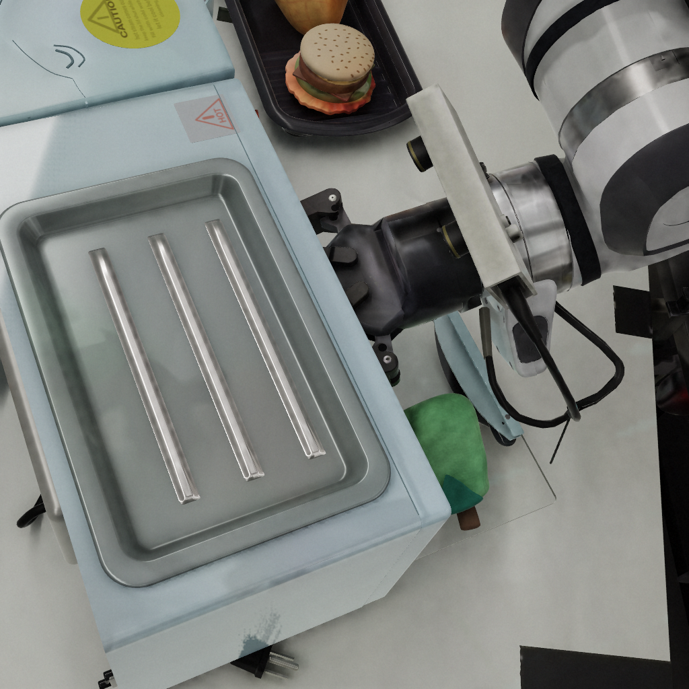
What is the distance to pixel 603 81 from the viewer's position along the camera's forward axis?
1.556 feet

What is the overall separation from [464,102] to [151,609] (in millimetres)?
630

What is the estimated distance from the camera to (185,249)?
0.519 meters

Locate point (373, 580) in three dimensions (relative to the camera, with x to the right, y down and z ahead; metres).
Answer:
(0.017, 0.139, 0.529)

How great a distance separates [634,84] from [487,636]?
38.5 centimetres

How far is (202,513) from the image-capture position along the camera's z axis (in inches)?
17.51

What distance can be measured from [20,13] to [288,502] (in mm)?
361

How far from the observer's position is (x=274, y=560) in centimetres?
42.9

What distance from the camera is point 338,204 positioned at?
23.56 inches

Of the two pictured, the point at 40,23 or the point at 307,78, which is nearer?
the point at 40,23

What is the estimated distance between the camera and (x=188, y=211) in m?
0.532

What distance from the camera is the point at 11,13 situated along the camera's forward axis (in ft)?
1.863

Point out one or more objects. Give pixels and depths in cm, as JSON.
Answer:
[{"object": "toy burger", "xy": [335, 72], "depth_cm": 79.7}, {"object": "gray metal tray", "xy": [188, 398], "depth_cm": 47.4}, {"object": "black power plug", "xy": [248, 661], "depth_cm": 58.4}]

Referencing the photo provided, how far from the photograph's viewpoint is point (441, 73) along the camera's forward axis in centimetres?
89.8

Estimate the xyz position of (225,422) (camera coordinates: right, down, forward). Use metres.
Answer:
(-0.063, 0.041, 0.470)

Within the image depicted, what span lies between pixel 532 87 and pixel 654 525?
14.16 inches

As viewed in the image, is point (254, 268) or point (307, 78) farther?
point (307, 78)

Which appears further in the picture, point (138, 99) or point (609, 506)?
point (609, 506)
